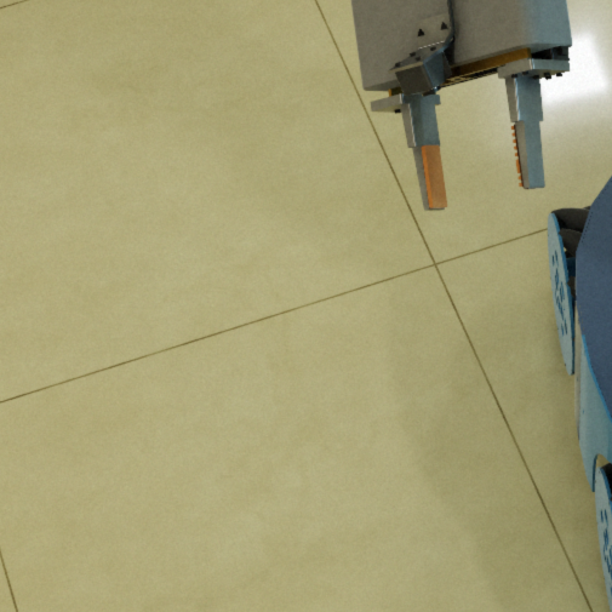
<question>What distance separates pixel (135, 344) from the camera? Round it.</question>
<answer>~2.8 m</answer>
<question>what depth is pixel (566, 548) at
Round it.</question>
<answer>~2.6 m</answer>
<question>i need the depth for pixel (320, 266)
Round it.</question>
<answer>~2.9 m</answer>
<question>At what distance from the camera does pixel (179, 382) appear? Round it.</question>
<answer>~2.8 m</answer>
